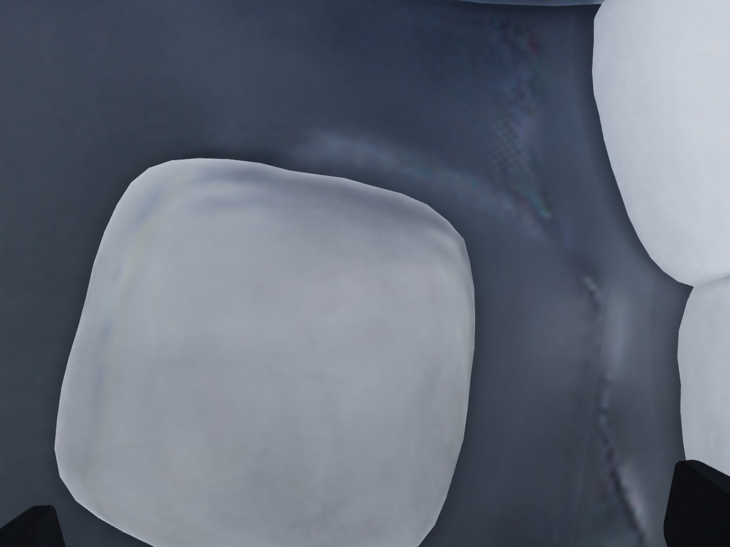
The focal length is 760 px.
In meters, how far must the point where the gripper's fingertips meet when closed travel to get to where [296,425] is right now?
0.04

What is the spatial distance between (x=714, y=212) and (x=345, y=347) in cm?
8.4

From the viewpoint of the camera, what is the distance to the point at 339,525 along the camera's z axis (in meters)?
0.15

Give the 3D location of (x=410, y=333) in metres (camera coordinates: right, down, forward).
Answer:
(0.009, 0.012, 0.154)

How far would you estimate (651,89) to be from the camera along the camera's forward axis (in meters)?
0.17

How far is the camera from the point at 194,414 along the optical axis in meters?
0.15

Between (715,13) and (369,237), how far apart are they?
0.09 metres

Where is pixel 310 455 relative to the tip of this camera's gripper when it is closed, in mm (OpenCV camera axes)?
(-11, 0, 38)

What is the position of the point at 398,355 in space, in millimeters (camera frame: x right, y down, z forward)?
(7, 17, 153)

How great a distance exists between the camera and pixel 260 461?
14.8cm

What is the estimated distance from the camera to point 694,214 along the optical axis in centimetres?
16.4

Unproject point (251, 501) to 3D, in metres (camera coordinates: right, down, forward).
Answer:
(-0.022, 0.045, 0.148)

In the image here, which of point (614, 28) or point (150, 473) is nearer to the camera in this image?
point (150, 473)

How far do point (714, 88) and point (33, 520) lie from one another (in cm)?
15.2

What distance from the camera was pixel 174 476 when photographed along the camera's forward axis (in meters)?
0.15

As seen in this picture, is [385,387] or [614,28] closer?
[385,387]

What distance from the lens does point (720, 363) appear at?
0.16m

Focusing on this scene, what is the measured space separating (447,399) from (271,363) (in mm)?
38

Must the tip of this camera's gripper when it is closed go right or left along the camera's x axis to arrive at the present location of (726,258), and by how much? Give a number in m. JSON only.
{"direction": "right", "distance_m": 0.078}

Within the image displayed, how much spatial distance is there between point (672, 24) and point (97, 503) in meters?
0.16

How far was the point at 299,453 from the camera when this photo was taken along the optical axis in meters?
0.15

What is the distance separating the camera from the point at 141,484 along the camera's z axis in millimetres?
148
